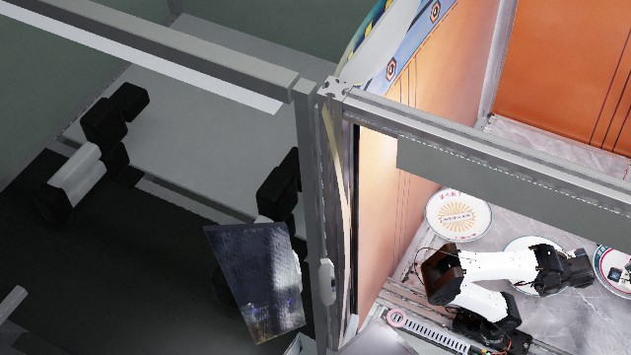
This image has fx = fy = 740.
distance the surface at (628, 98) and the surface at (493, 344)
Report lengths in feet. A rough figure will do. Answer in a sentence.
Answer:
In the real scene, the surface at (628, 98) and the surface at (493, 344) are separated by 3ft, point to point.
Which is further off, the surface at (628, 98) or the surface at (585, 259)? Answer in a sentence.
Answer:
Out of the surface at (628, 98) and the surface at (585, 259), the one further from the camera is the surface at (628, 98).
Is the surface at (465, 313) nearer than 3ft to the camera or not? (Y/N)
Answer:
N.
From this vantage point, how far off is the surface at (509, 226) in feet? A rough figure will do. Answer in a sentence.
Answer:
The surface at (509, 226) is at a depth of 7ft.
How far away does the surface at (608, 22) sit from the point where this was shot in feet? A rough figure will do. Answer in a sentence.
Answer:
The surface at (608, 22) sits 7ft from the camera.
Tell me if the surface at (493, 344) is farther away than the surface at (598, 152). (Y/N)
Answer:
N.
